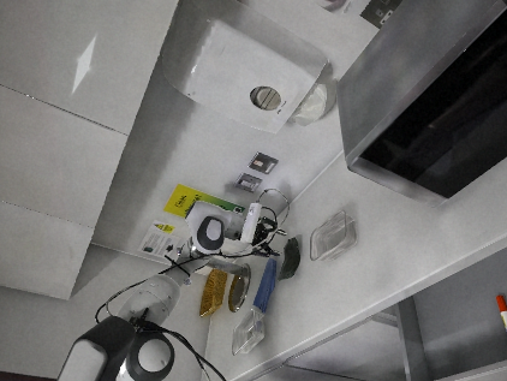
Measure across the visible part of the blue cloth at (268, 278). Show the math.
Real size ≈ 19.0 cm
Endpoints: (259, 308), (275, 260)
Size in pixels = √((275 - 259)² + (308 - 260)²) = 51 px
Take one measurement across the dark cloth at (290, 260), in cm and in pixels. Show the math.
Real size ≈ 14.1 cm
Endpoints: (287, 278), (295, 238)
Size in pixels = √((295 - 287)² + (278 - 238)²) = 41 px
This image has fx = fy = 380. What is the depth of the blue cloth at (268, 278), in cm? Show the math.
Depth = focal length · real size / size in pixels = 380 · 19.0 / 51 = 141.6 cm
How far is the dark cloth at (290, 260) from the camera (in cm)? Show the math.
Depth = focal length · real size / size in pixels = 380 · 14.1 / 41 = 130.7 cm
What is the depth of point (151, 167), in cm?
138.2
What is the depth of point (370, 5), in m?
0.931
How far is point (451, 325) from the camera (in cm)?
91.8
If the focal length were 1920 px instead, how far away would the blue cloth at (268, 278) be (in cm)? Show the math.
Depth = focal length · real size / size in pixels = 1920 · 19.0 / 51 = 715.3 cm
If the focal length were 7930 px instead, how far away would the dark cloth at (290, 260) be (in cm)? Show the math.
Depth = focal length · real size / size in pixels = 7930 · 14.1 / 41 = 2727.1 cm
